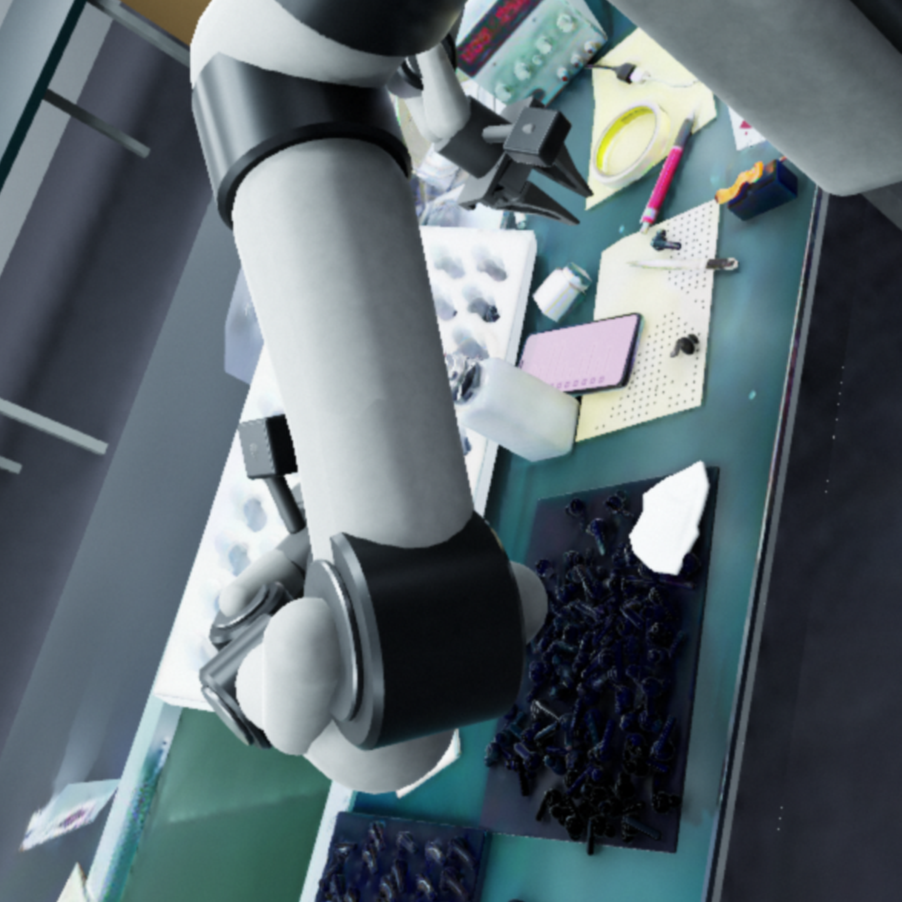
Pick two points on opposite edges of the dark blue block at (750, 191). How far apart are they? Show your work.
Physical span ≈ 6.0 cm
Endpoints: (727, 202), (793, 173)
Apparent span = √((793 − 727)² + (202 − 173)²) = 72 px
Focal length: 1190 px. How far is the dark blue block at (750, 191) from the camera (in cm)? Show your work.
Depth = focal length × physical span ÷ apparent span = 1190 × 6.0 ÷ 72 = 99.2 cm
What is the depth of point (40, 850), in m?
1.551
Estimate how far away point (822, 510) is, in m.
1.775
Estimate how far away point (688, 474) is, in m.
0.950
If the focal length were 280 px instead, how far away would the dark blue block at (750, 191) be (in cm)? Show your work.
Depth = focal length × physical span ÷ apparent span = 280 × 6.0 ÷ 72 = 23.3 cm
